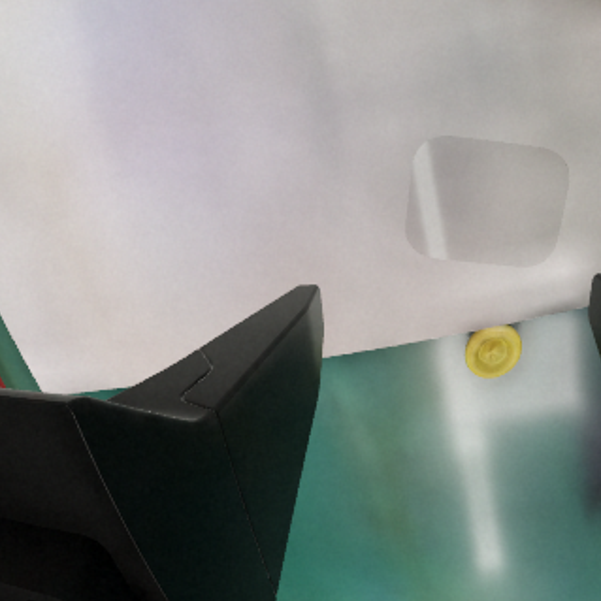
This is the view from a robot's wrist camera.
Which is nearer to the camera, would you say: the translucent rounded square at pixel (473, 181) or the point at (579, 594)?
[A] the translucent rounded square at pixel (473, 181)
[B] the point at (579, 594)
A
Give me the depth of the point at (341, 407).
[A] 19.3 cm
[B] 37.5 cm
A
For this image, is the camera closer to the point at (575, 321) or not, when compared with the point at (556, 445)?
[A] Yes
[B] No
A
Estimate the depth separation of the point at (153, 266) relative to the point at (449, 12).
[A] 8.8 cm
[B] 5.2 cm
B
